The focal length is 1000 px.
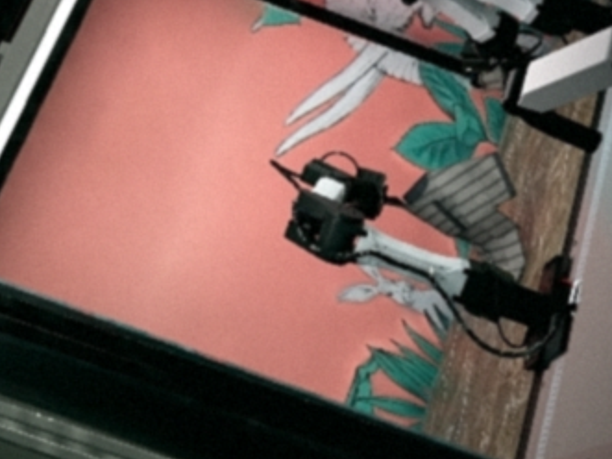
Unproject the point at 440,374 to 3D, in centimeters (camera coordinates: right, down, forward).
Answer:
(32.2, 34.4, 237.5)

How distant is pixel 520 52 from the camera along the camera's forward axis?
207.9 centimetres

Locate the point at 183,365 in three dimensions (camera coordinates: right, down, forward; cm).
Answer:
(-15.8, 17.6, 130.1)

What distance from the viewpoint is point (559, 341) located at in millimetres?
1584

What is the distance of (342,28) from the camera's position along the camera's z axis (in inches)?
107.47

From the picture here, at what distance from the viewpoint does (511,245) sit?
2.030 meters

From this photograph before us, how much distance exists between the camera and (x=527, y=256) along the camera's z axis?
199.8 centimetres

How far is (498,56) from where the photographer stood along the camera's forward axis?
2.037m

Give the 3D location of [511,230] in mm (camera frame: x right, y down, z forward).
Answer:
(417, 1, 2019)

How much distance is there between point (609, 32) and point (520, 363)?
3.023ft

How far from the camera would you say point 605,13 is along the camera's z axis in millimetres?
1888

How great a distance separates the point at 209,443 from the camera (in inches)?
76.92

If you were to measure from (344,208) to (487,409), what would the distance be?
50.8 centimetres

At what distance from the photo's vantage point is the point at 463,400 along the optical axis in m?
2.097
